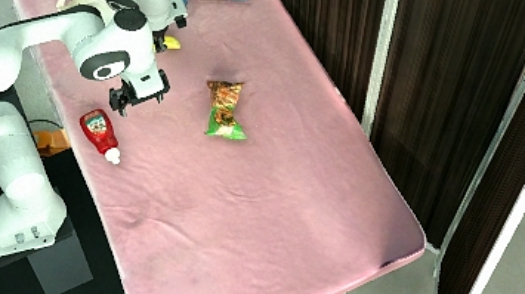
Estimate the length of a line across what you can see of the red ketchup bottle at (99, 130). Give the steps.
Real size ≈ 7.8 cm
Opposite edges: (87, 138), (112, 124)
Apparent size = √((112 - 87)² + (138 - 124)²) = 29 px
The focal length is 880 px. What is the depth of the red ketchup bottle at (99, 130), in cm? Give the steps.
Distance from the camera = focal length · real size / apparent size = 880 · 7.8 / 29 = 236.7 cm
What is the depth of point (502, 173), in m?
1.98
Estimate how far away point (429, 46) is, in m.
2.12
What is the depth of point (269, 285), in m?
2.13
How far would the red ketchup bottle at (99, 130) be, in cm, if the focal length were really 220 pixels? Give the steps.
Distance from the camera = focal length · real size / apparent size = 220 · 7.8 / 29 = 59.2 cm
